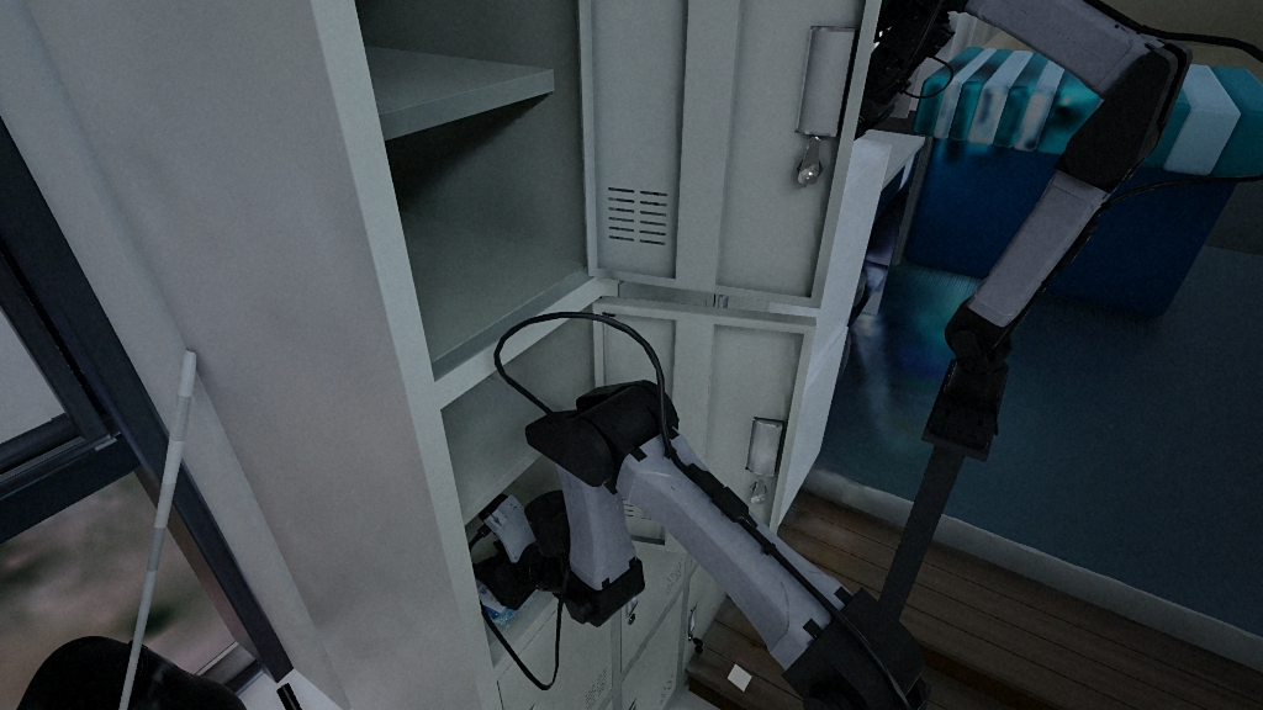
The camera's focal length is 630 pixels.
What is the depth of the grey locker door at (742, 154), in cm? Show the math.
Real size ≈ 25.8 cm
Opposite edges: (584, 154), (850, 154)
Size in the image = 850 - 584 = 266 px
Depth = focal length * real size / size in the image = 630 * 25.8 / 266 = 61.1 cm
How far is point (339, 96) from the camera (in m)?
0.403
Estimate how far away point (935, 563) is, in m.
1.863
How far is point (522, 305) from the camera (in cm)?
66.8
